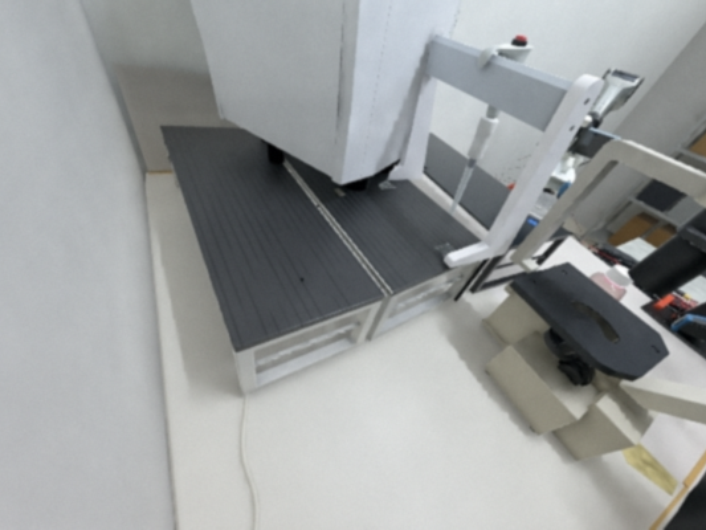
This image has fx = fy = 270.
(1) Measure how far the pipette controller at [485, 126] and the riser shelf at [233, 215] are from each other. Tell me briefly.
Solution: Estimated: 42 centimeters.
(2) Measure how far the surface at [199, 41] and the surface at [3, 319] are from each other. Tell me briefly.
Solution: Estimated: 67 centimeters.
(3) Measure how far the surface at [109, 448] and the surface at [337, 273] are from each other. Tell me briefly.
Solution: Estimated: 26 centimeters.
